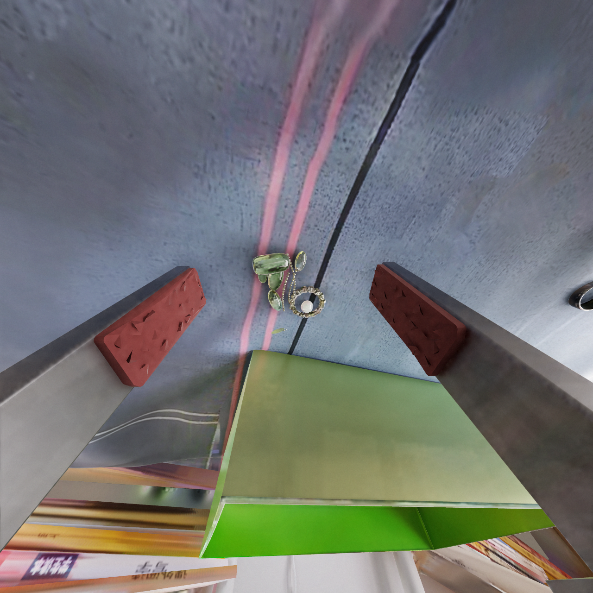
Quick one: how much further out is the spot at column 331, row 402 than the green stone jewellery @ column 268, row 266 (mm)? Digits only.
30

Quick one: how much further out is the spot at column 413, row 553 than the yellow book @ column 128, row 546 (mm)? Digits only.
159

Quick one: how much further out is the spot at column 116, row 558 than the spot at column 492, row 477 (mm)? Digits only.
72

